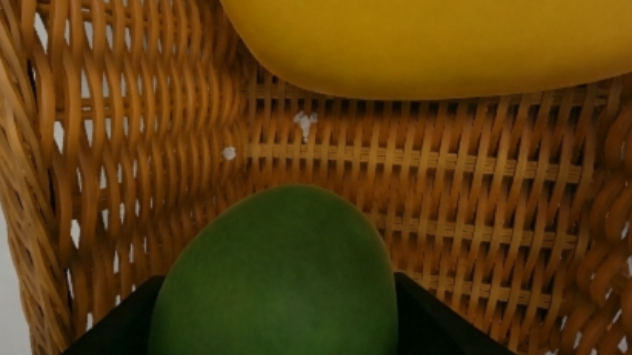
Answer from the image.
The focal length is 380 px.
Prompt: Who is nearer to the camera, point x=212, y=172 or point x=288, y=257?
Response: Point x=288, y=257

Prompt: Who is nearer to the camera, the green lime at x=257, y=294 or point x=191, y=39?
Response: The green lime at x=257, y=294

Prompt: is point x=29, y=311 closer than 4 cm to the camera
Response: No

Prompt: Please verify whether the lens is less than 3 cm from point x=299, y=329.
Response: No

Prompt: Report the point-to-point distance between the green lime at x=257, y=294 and point x=36, y=63.
Response: 7.3 cm

